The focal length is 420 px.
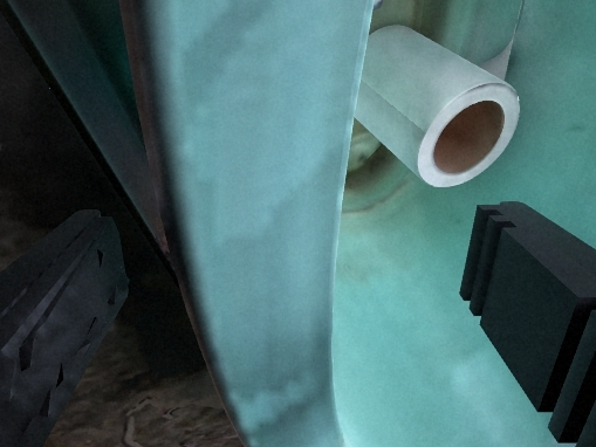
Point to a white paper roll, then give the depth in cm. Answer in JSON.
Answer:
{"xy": [405, 109], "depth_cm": 25.4}

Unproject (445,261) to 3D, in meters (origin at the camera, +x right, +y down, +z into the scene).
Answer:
(0.116, 0.031, 0.343)

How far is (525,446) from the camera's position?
28.3 cm

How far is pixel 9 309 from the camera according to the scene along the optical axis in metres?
0.042

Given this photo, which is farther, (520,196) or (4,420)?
(520,196)

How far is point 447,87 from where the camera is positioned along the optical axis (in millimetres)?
239

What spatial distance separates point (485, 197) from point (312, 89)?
0.321m

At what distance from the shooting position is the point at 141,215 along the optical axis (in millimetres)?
190

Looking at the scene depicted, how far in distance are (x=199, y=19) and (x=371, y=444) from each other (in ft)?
0.628

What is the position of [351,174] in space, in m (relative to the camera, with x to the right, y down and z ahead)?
(0.047, -0.043, 0.381)

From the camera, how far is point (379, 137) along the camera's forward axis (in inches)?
11.40

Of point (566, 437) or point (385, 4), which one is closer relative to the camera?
point (566, 437)

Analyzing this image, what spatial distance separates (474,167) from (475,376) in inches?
5.84

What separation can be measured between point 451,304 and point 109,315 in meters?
0.311

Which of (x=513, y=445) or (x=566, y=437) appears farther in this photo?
(x=513, y=445)

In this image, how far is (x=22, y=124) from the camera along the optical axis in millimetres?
144

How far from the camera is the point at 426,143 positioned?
0.807 feet

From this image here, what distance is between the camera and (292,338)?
5.6cm
